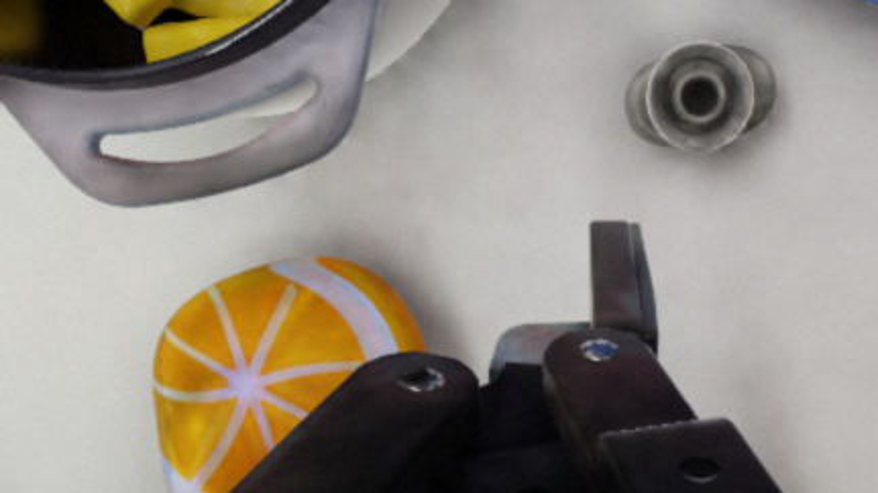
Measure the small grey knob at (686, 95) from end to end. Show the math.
Physical size ≈ 2.9 cm
Opposite edges: (625, 95), (776, 95)
Size in the image = 776 - 625 = 151 px
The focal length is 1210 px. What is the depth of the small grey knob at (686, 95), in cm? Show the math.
Depth = focal length * physical size / size in the image = 1210 * 2.9 / 151 = 23.2 cm
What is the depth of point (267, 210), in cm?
26.0
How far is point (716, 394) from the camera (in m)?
0.250
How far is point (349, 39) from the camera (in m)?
0.178
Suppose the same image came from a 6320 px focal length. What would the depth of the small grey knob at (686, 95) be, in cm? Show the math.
Depth = focal length * physical size / size in the image = 6320 * 2.9 / 151 = 121.4 cm
